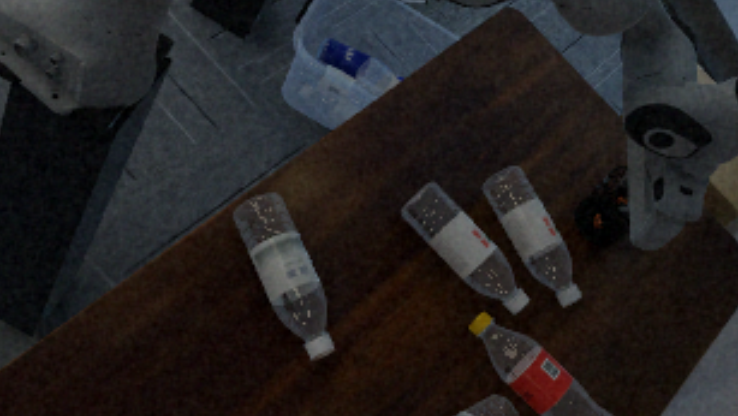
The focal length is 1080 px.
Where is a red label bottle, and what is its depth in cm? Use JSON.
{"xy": [534, 376], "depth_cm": 137.0}
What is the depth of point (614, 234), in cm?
156.4
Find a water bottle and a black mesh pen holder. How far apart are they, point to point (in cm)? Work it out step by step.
Water bottle: pixel (465, 248), depth ≈ 141.7 cm
Black mesh pen holder: pixel (597, 236), depth ≈ 160.5 cm
Offset in the image plane ≈ 19.7 cm
Depth offset = 160.5 − 141.7 = 18.8 cm
Total distance = √(offset in the image plane² + depth offset²) = √(19.7² + 18.8²) = 27.2 cm
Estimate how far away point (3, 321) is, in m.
1.876
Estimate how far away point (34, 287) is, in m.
1.733
